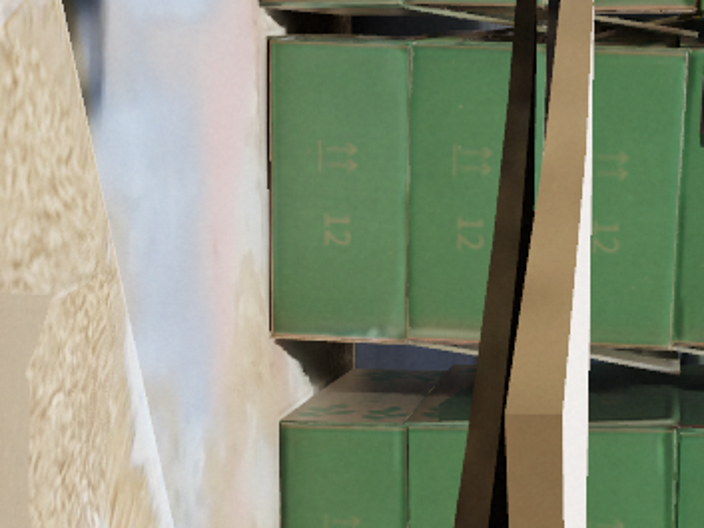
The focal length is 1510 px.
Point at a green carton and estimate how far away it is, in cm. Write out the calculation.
Position in the image: (314, 248)
Opposite edges: (389, 35), (394, 344)
Span in pixels = √((394 - 389)² + (344 - 35)²) = 309 px
Real span ≈ 19.6 cm
Distance from the camera = focal length · real span / span in pixels = 1510 · 19.6 / 309 = 95.8 cm
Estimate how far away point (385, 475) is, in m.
1.018
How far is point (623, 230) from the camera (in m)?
0.964
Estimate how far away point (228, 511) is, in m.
0.903
